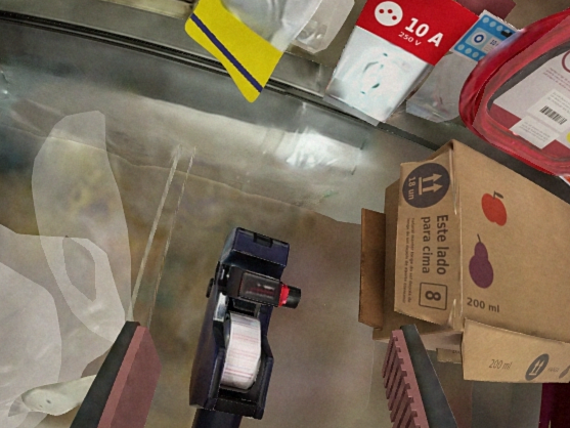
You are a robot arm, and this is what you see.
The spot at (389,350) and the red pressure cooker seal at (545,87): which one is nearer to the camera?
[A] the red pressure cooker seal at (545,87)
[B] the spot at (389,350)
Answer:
[B] the spot at (389,350)
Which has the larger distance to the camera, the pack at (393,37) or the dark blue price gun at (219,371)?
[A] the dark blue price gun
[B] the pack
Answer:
[B] the pack
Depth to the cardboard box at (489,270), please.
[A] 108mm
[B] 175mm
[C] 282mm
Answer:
[C] 282mm
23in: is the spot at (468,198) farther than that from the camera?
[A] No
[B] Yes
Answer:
[A] No
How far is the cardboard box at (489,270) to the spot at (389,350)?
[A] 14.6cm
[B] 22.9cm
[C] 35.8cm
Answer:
[B] 22.9cm
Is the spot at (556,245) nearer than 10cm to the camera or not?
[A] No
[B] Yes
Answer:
[A] No
